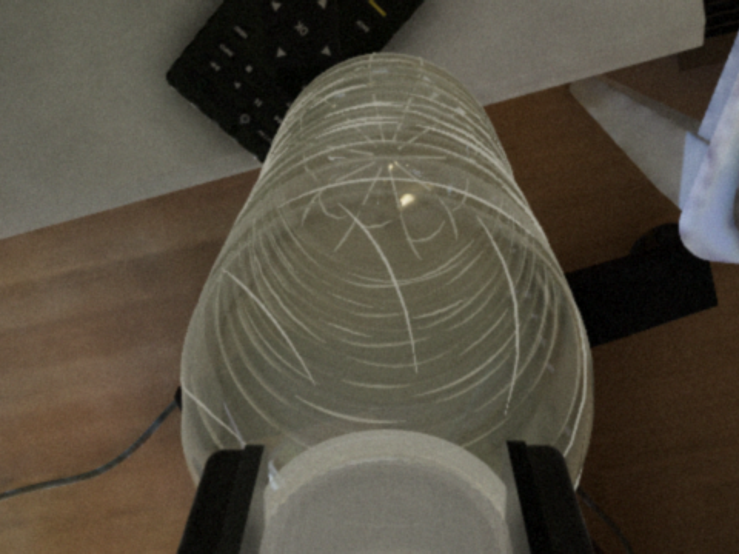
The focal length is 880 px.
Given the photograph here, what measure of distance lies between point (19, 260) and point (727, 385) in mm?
906

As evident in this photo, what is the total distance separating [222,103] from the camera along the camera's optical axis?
1.096 feet

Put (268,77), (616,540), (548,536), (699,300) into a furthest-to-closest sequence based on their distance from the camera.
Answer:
(616,540) > (699,300) > (268,77) > (548,536)

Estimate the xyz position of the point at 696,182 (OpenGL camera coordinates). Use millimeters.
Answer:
(205, 59, -546)

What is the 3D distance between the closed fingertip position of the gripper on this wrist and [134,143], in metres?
0.291

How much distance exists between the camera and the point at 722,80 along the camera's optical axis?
0.570m

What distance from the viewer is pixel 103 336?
1.114m

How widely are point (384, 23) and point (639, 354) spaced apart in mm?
882

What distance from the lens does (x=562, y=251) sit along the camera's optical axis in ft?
3.479

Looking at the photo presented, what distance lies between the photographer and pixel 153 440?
117.2 cm

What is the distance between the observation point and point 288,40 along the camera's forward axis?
32.4 cm

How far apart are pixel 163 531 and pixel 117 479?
4.04 inches

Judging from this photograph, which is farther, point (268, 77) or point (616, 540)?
point (616, 540)

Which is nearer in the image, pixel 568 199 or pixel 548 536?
pixel 548 536

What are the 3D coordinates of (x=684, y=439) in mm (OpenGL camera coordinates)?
(419, -216, -1158)

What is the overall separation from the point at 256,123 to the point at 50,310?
0.849 metres

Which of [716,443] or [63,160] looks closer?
[63,160]

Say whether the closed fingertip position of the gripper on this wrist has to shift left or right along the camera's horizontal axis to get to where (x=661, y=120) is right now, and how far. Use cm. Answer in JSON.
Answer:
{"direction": "right", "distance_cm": 21.7}

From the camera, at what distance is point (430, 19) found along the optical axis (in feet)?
1.126

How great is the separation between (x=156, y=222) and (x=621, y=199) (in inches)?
21.85

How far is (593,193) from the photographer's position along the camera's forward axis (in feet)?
3.385

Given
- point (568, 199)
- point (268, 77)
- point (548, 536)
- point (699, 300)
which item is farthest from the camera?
point (568, 199)

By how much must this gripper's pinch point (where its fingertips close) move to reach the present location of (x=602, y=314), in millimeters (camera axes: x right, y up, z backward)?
(255, -14, -855)

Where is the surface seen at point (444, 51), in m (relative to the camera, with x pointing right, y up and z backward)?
(0.030, 0.090, -0.348)

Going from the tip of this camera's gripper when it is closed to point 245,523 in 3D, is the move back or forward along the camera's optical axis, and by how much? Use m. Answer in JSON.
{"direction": "back", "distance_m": 0.018}

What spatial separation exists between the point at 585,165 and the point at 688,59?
0.160 m

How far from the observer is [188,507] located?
47.72 inches
